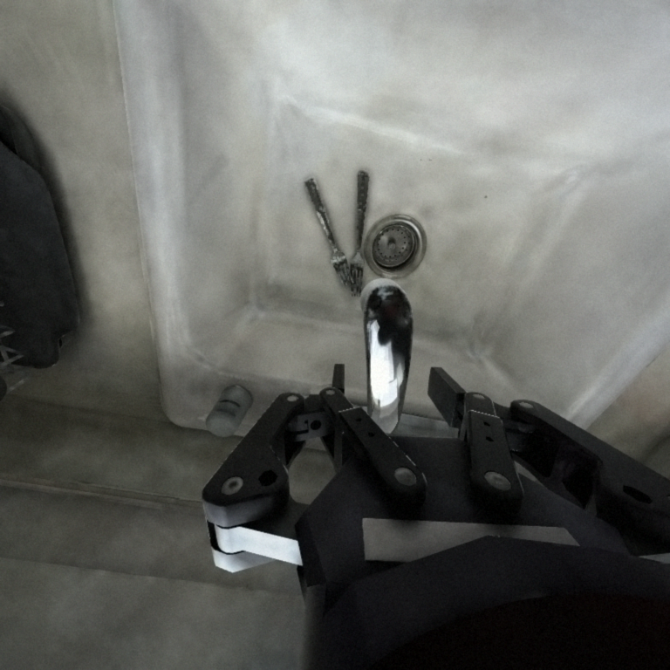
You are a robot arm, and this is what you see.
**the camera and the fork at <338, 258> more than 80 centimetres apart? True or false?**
false

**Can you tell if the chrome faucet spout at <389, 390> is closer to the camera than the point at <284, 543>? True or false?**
false

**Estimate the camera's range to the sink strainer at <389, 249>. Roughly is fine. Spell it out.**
forty-seven centimetres

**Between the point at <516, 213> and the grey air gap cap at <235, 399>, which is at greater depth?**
the point at <516, 213>

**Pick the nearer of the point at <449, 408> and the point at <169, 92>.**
the point at <449, 408>

